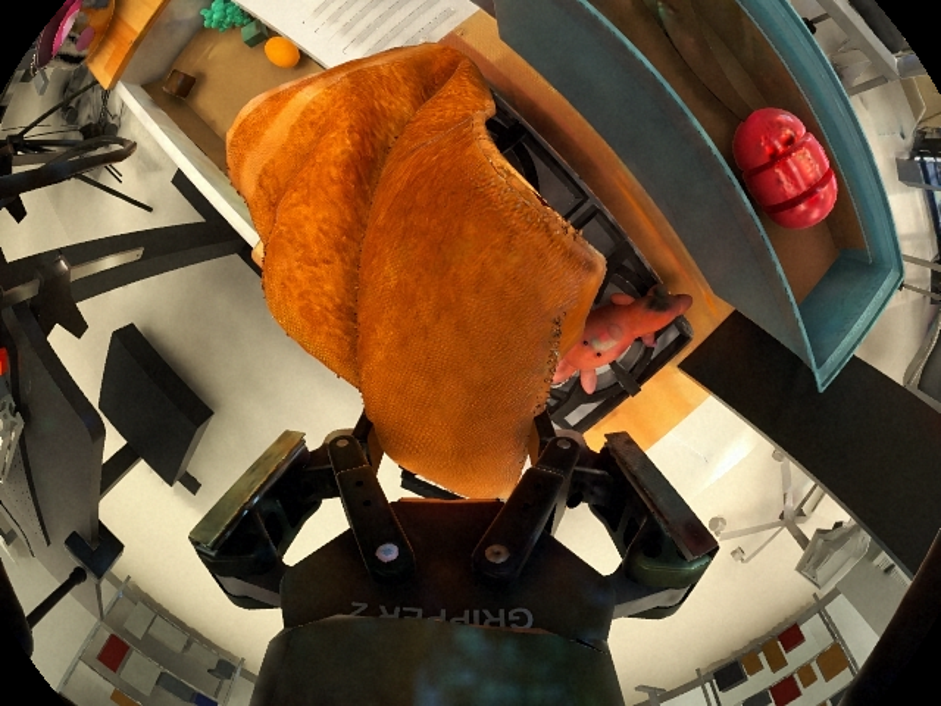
**Question:** The gripper should point straight at the egg-shaped toy located at (281, 46). How far must it move in each in-plane direction?
A. 186 mm to the right, 289 mm up
B. 186 mm to the right, 289 mm down
C. 186 mm to the left, 289 mm up
D. 186 mm to the left, 289 mm down
**Answer:** C

**Question:** Camera-to-egg-shaped toy located at (281, 46) range?
A. 249 mm
B. 786 mm
C. 140 mm
D. 442 mm
**Answer:** A

